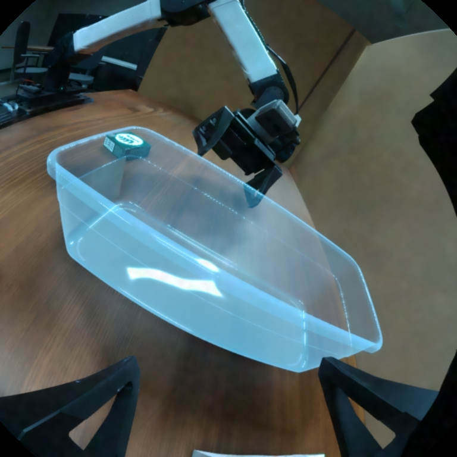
Gripper-to-clear plastic container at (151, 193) alignment offset, please. Tell me briefly.
It needs 3.7 inches to the left and 3.5 inches up.

Of the point at (12, 231) and the point at (301, 431), which do my fingertips lie closer to? Tell me briefly.
Closest is the point at (301, 431).

Work out where to send the fingers, relative to themselves, to reach the point at (68, 299). Reply in plain English.
To get to the point at (68, 299): 5.3 inches to the left, 0.2 inches up and 1.8 inches forward.

Approach-axis distance from fingertips to the clear plastic container, please. Tell me briefly.
6.5 inches in the pointing direction.

